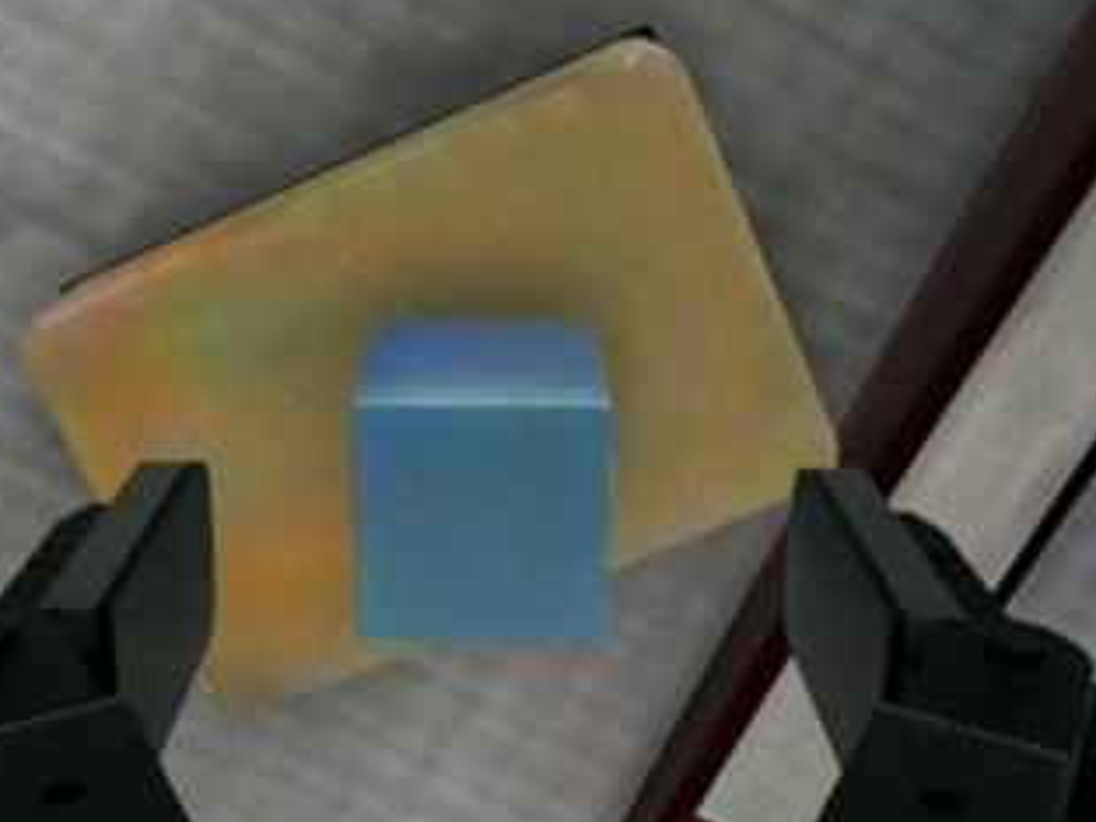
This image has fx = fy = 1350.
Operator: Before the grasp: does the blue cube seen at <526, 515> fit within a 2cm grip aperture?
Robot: No
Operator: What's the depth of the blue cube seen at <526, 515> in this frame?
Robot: 16.7cm
